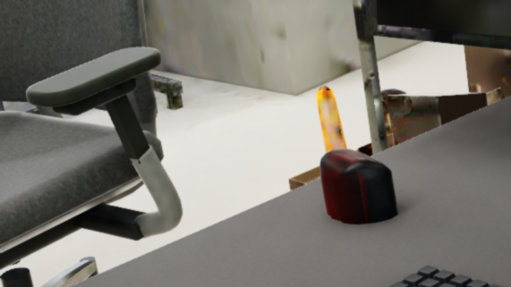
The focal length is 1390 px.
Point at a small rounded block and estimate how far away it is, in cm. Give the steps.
Location: (354, 185)
Endpoints: (352, 149), (364, 224)
Apparent span = sqrt((364 - 352)**2 + (224 - 149)**2) = 76 px
Physical span ~ 7.7 cm
Distance = focal length * physical span / apparent span = 1390 * 7.7 / 76 = 140.8 cm
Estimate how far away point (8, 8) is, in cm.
248.8
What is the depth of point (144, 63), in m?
2.137
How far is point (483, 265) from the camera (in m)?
1.272
